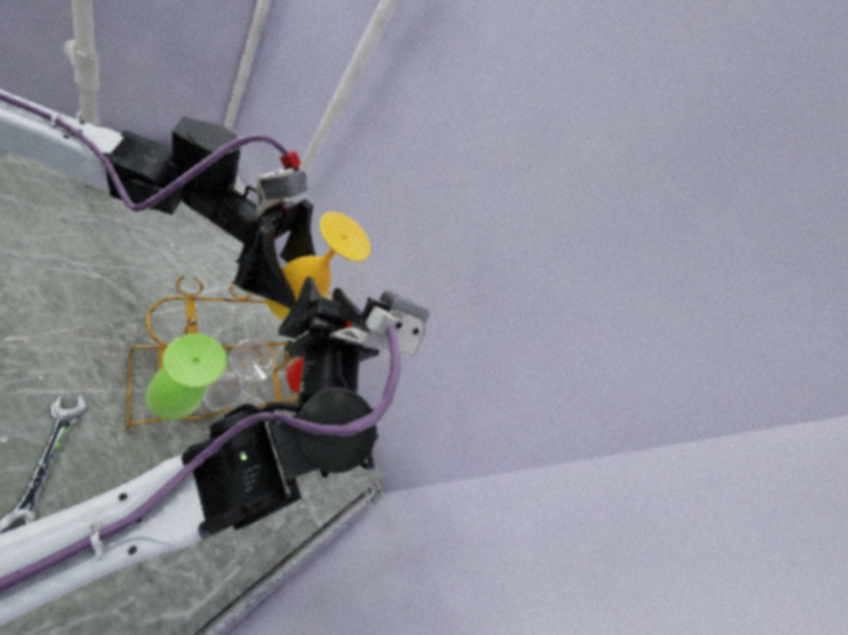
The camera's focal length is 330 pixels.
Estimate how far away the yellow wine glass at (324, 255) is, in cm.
45.1
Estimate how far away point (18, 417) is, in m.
0.559
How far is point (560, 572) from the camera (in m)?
0.378
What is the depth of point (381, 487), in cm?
91.3
